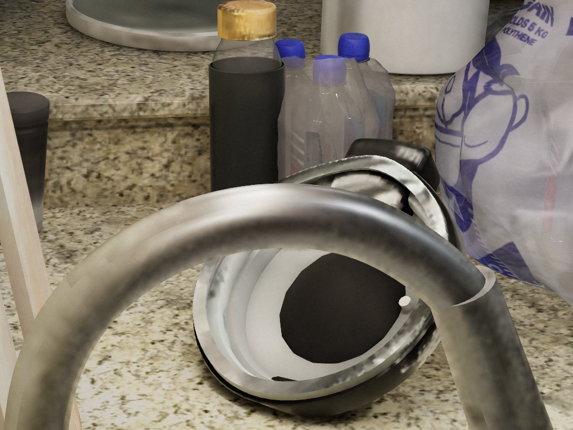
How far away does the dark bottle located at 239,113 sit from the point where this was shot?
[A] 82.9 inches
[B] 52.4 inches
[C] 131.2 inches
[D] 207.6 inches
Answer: B
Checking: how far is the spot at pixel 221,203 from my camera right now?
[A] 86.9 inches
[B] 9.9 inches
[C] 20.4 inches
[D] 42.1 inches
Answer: C
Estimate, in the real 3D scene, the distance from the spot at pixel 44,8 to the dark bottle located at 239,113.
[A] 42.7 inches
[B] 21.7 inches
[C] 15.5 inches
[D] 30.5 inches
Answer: B
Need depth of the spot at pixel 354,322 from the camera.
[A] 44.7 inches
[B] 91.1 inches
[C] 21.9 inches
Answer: A
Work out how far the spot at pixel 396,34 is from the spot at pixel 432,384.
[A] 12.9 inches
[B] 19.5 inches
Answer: B
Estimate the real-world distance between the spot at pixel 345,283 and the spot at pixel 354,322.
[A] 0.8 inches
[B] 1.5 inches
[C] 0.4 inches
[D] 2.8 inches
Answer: B
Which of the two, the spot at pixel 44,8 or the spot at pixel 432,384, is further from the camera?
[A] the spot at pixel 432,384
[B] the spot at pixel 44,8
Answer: B
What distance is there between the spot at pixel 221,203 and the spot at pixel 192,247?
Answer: 0.7 inches
